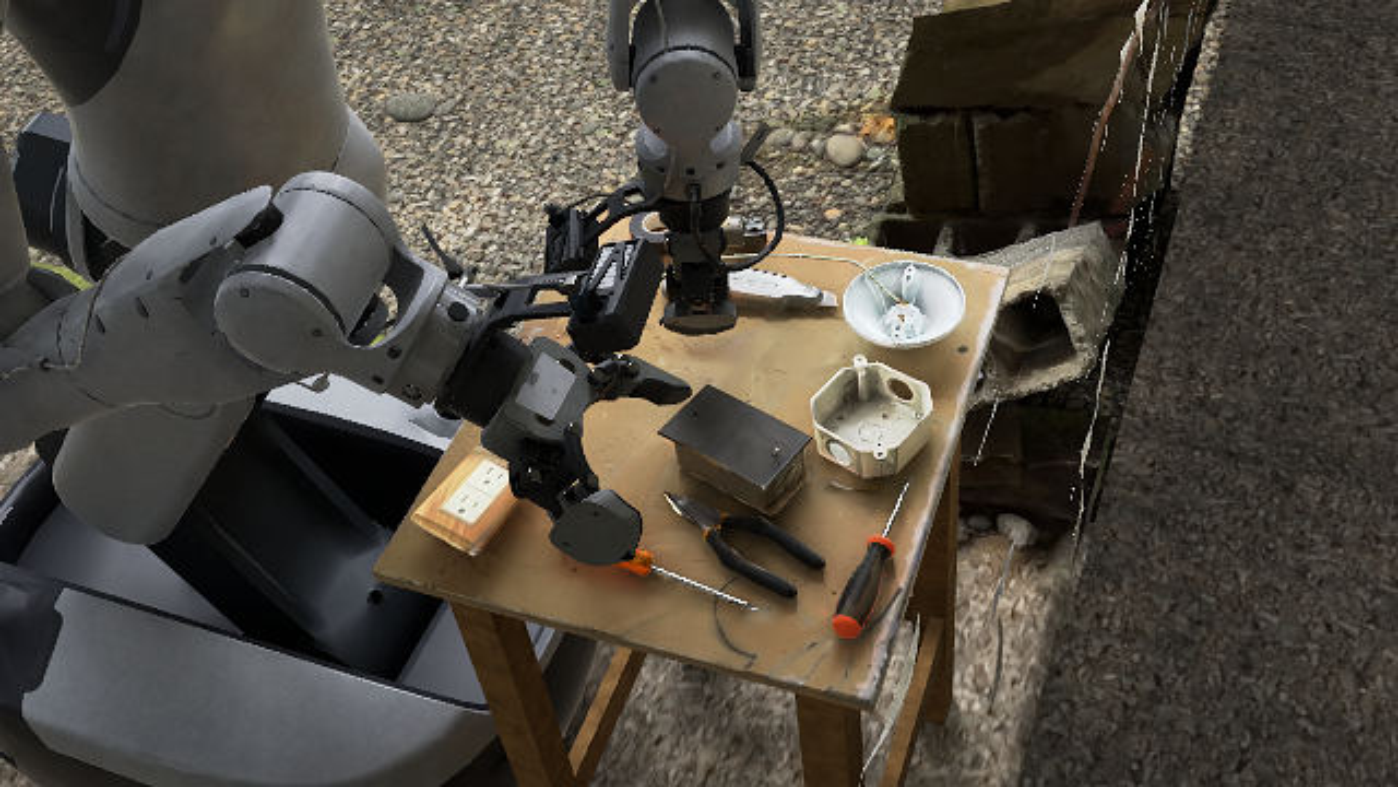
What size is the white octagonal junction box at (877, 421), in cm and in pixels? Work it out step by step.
Actual size ≈ 9.7 cm
Endpoints: (819, 389), (921, 446)
Size in the image = √((921 - 819)² + (446 - 389)²) = 117 px
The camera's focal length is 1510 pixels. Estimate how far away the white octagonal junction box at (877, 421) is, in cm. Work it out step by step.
Distance = focal length × actual size / size in the image = 1510 × 9.7 / 117 = 125.2 cm
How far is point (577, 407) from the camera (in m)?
0.89
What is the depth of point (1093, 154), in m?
2.04
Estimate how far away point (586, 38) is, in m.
3.12
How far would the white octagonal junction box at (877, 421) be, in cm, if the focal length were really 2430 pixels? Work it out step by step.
Distance = focal length × actual size / size in the image = 2430 × 9.7 / 117 = 201.5 cm
